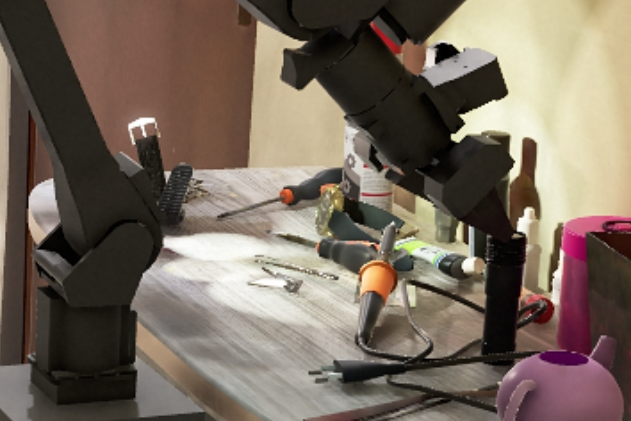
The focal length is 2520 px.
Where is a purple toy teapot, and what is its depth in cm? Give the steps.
Location: (532, 411)
Edges: (499, 420), (620, 387)
Span in the image = √((620 - 499)² + (420 - 387)²) = 125 px
Actual span ≈ 8.8 cm
Depth = focal length · actual span / span in the image = 2520 · 8.8 / 125 = 177.4 cm
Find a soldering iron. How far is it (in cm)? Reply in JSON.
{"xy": [371, 302], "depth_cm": 204.3}
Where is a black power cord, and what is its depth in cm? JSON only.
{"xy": [348, 368], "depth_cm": 189.6}
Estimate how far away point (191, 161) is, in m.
3.069
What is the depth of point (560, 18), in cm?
218.0
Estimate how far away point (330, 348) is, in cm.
199.7
